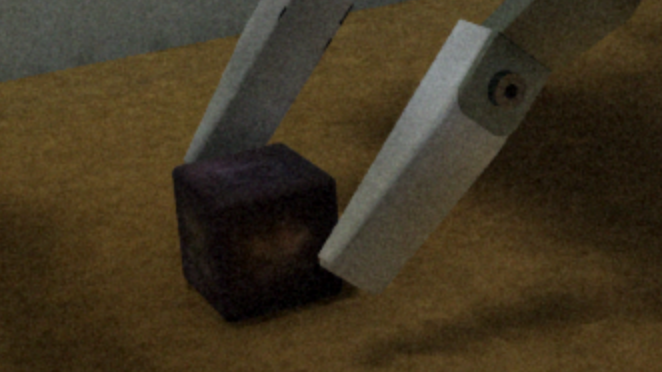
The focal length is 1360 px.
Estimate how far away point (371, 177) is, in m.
0.29
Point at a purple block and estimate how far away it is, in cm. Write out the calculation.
Location: (251, 267)
Endpoints: (242, 151), (278, 311)
Apparent span = sqrt((278 - 242)^2 + (311 - 151)^2) = 164 px
Actual span ≈ 4.2 cm
Depth = focal length * actual span / apparent span = 1360 * 4.2 / 164 = 34.8 cm
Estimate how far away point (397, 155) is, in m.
0.29
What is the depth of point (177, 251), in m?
0.37
